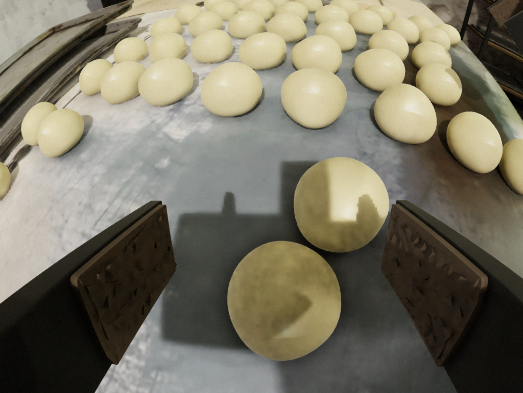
distance from fingertips to pixel (333, 193) (cm)?
5.9 cm
distance from fingertips to the dough ball at (437, 84) (cm)?
25.8 cm
distance from fingertips to the raw dough ball at (279, 300) (cm)?
3.3 cm
